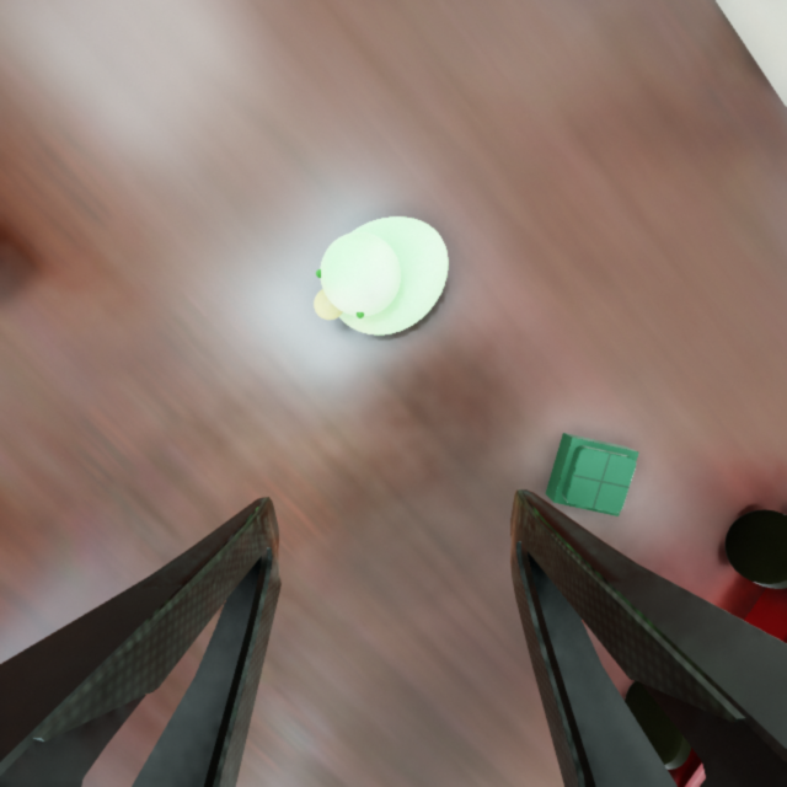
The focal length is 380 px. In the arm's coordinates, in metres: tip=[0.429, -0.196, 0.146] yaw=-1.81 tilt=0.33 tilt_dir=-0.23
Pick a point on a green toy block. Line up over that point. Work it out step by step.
Green toy block: at (597, 474)
Going straight down, the gripper lands at: (392, 435)
Offset right in the image ≈ 0.089 m
Offset up in the image ≈ -0.016 m
Image right, in the arm's axes = (cos(yaw), sin(yaw)) = (cos(-1.81), sin(-1.81)) = (-0.237, -0.972)
Image up, in the arm's axes = (-sin(yaw), cos(yaw)) = (0.972, -0.237)
Move = offset right × image right + offset up × image up = 0.089 × (-0.237, -0.972) + (-0.016) × (0.972, -0.237) = (-0.037, -0.083) m
Goal = tip + move = (0.429, -0.196) + (-0.037, -0.083) = (0.392, -0.279) m
Length of the move = √((-0.037)² + (-0.083)²) = 0.091 m
Lined up before the move (within 0.02 m)? 0.091 ≥ 0.02, so no
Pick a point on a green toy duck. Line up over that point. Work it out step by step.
Green toy duck: at (363, 277)
Going straight down, the gripper lands at: (392, 435)
Offset right in the image ≈ -0.007 m
Offset up in the image ≈ 0.064 m
Image right, in the arm's axes = (cos(yaw), sin(yaw)) = (cos(-1.81), sin(-1.81)) = (-0.237, -0.972)
Image up, in the arm's axes = (-sin(yaw), cos(yaw)) = (0.972, -0.237)
Move = offset right × image right + offset up × image up = -0.007 × (-0.237, -0.972) + 0.064 × (0.972, -0.237) = (0.064, -0.008) m
Goal = tip + move = (0.429, -0.196) + (0.064, -0.008) = (0.493, -0.204) m
Length of the move = √(0.064² + (-0.008)²) = 0.064 m
Lined up before the move (within 0.02 m)? 0.064 ≥ 0.02, so no
